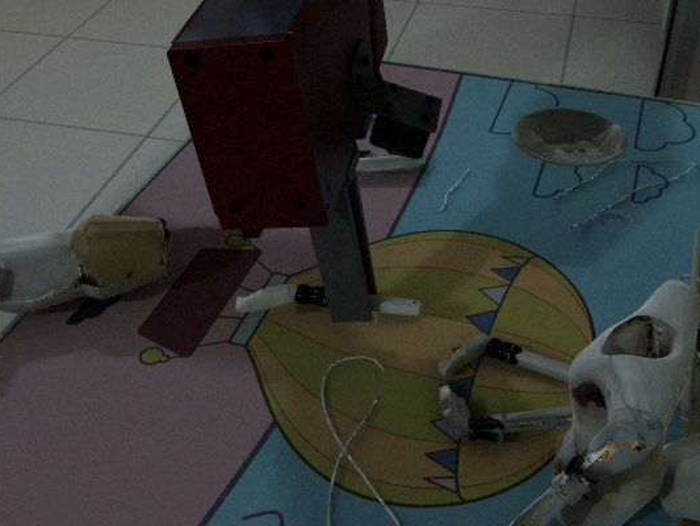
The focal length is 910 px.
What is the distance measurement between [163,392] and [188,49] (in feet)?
0.681

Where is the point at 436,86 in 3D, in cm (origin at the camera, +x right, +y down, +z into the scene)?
(6.7, -13.6, 70.2)

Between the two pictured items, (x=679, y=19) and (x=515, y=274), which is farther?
(x=679, y=19)

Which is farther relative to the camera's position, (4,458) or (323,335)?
(323,335)

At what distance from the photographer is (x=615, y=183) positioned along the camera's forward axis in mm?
592

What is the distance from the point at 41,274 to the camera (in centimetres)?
47.7

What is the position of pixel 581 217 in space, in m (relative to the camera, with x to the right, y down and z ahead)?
(0.143, -0.028, 0.563)

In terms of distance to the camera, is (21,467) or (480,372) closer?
(21,467)

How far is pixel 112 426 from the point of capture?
43.7 centimetres

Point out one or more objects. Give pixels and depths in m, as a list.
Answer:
- shallow oval container (532, 136): 0.673 m

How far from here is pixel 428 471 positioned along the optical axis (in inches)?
16.22

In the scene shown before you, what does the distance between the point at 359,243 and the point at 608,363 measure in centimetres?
15.9

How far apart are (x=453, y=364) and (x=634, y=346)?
11.9cm

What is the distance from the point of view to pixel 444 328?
1.596ft

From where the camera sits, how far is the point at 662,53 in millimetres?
1642

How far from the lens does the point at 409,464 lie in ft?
1.362

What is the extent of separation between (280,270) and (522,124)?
0.233 meters

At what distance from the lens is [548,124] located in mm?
673
